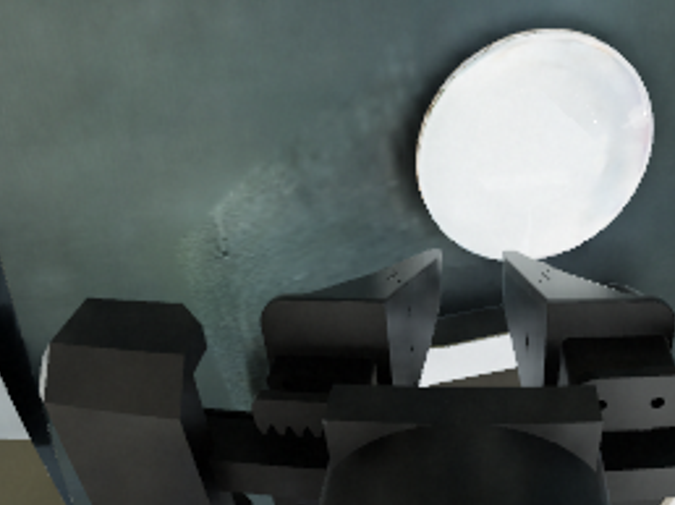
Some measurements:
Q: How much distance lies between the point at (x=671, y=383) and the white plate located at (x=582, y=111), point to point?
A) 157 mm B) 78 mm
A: A
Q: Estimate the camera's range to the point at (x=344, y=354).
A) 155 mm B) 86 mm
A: A
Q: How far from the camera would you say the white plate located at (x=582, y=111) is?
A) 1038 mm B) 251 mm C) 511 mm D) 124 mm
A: B
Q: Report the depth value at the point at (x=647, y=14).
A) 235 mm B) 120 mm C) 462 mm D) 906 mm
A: A
